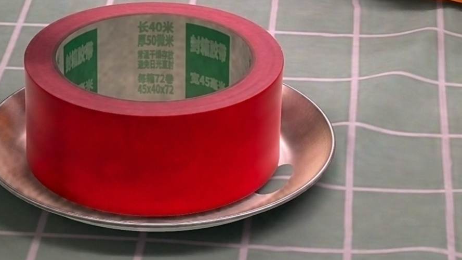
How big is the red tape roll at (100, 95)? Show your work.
Actual span: about 9.8 cm
Opposite edges: (25, 109), (281, 109)
Apparent span = 281 - 25 = 256 px
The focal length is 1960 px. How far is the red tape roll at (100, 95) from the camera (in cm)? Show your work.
Depth = focal length * actual span / apparent span = 1960 * 9.8 / 256 = 75.0 cm
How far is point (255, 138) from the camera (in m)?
0.74
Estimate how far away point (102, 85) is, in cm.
80.4
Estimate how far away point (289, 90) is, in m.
0.81
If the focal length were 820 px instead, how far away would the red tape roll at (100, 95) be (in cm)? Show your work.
Depth = focal length * actual span / apparent span = 820 * 9.8 / 256 = 31.4 cm
